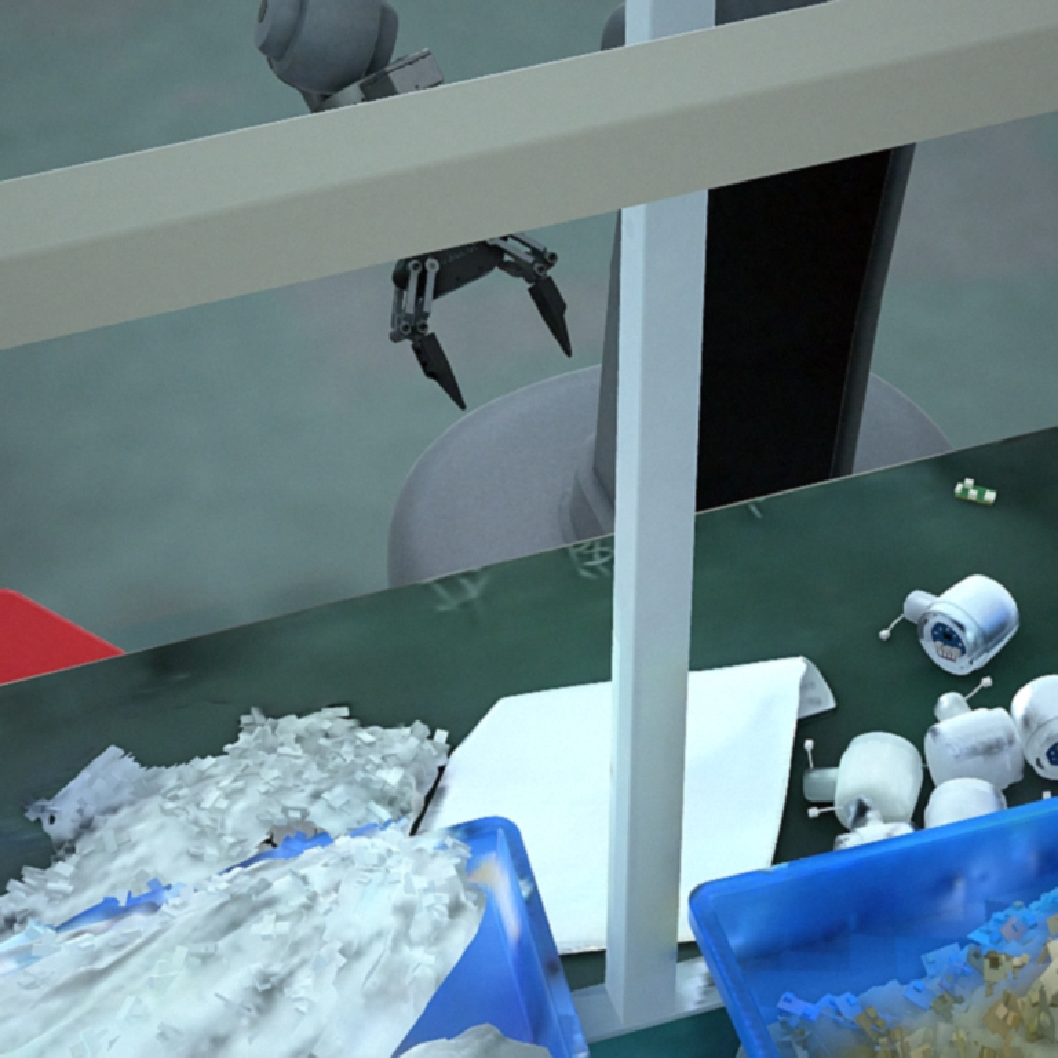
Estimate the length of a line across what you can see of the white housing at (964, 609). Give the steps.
Physical size ~ 7.3 cm
Endpoints: (930, 656), (988, 578)
Size in pixels = sqrt((988 - 930)**2 + (656 - 578)**2) = 97 px
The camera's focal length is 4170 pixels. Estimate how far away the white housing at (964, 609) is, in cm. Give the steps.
Depth = focal length * physical size / size in pixels = 4170 * 7.3 / 97 = 313.8 cm
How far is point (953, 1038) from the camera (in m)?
2.786
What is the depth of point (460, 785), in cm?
299.1
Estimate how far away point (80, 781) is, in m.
2.987
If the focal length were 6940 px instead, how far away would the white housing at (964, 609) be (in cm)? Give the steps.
Depth = focal length * physical size / size in pixels = 6940 * 7.3 / 97 = 522.3 cm
